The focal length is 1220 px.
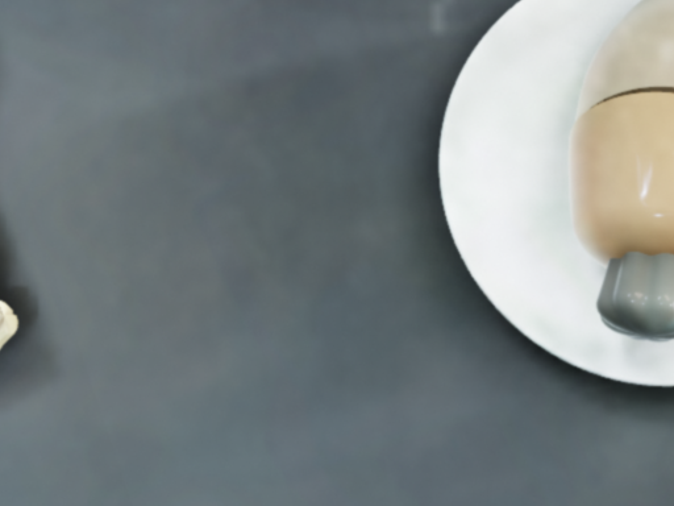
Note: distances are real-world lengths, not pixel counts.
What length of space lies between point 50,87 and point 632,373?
15.1 centimetres

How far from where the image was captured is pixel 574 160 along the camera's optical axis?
264mm

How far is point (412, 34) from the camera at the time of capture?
298 millimetres

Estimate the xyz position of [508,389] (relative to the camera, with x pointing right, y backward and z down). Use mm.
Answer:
(39, -282, 31)

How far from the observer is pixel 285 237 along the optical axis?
0.942 ft

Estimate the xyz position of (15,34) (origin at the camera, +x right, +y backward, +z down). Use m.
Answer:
(-0.078, -0.294, -0.053)

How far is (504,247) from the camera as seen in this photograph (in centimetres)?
27.7

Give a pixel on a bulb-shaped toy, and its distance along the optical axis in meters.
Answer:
(624, 177), 0.250 meters

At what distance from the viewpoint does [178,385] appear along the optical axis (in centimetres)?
27.9

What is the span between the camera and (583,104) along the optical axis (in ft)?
0.890

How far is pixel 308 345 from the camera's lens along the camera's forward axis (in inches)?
11.12

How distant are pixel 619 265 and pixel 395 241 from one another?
0.183 ft

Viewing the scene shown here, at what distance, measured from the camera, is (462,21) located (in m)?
0.299
